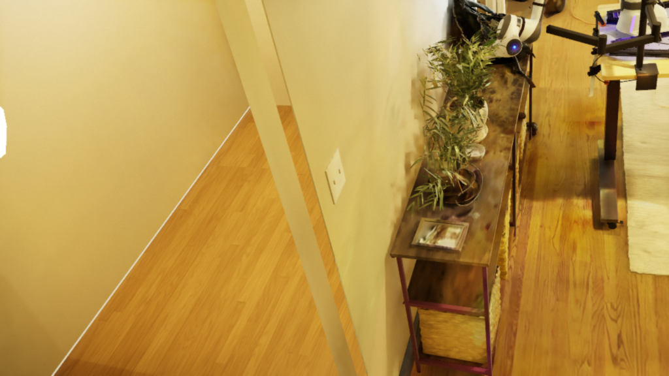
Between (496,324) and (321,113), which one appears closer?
(321,113)

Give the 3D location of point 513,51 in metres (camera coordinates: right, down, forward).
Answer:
(0.759, -0.579, 2.630)

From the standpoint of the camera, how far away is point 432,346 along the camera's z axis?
8.643 feet

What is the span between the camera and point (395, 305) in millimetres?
2452

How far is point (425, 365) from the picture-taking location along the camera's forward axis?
2757 mm

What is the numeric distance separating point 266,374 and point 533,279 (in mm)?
1356

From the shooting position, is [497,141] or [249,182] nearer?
[497,141]

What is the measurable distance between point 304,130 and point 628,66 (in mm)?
1756

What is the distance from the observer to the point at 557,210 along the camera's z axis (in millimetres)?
3324

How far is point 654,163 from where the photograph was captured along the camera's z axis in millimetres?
3435

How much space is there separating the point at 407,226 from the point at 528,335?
893 mm

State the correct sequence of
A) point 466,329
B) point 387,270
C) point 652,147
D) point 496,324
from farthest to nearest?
point 652,147
point 496,324
point 466,329
point 387,270

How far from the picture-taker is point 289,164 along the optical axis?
68.39 inches

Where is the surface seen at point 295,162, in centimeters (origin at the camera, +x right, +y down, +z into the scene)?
(-26.0, -16.8, 413.7)

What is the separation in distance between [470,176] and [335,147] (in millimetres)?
909

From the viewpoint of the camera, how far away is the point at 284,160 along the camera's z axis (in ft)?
5.605

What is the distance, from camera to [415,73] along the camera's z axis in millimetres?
2526
